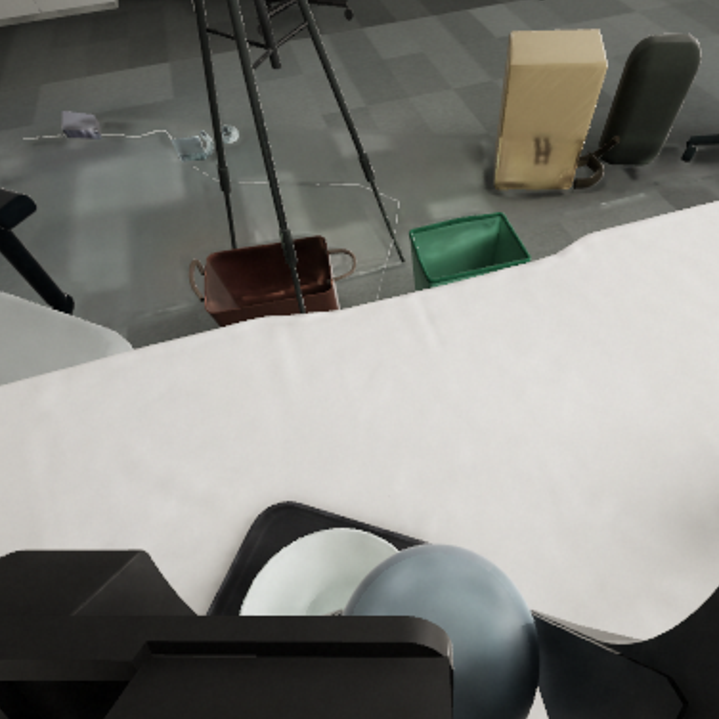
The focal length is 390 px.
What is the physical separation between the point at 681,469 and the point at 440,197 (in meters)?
1.796

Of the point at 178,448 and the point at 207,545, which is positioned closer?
the point at 207,545

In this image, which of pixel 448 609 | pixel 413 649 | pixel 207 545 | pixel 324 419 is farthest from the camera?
pixel 324 419

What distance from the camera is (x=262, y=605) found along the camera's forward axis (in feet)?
0.782

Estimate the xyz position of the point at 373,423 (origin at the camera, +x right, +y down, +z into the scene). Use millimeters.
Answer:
(18, 69, 370)

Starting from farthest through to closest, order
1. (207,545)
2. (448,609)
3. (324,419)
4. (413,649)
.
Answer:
(324,419) → (207,545) → (448,609) → (413,649)

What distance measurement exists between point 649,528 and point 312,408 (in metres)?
0.322

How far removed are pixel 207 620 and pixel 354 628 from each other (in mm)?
15

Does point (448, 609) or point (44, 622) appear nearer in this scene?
point (44, 622)

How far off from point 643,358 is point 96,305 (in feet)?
6.199

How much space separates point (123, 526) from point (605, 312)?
0.519m

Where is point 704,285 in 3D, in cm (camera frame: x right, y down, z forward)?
(39.8, -7.9, 41.4)

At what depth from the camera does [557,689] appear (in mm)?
85

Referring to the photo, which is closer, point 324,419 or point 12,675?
point 12,675

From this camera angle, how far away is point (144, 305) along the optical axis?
1.726 m

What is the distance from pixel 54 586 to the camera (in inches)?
1.82

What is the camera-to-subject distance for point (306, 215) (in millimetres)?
1957

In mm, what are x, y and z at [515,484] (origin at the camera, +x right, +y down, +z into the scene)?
(139, 113, 305)

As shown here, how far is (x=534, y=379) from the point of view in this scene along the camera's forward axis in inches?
14.63

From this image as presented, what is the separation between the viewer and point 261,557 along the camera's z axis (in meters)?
0.302

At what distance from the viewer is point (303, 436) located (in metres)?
0.374

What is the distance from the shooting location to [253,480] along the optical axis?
1.158 feet

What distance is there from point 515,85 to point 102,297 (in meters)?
1.743
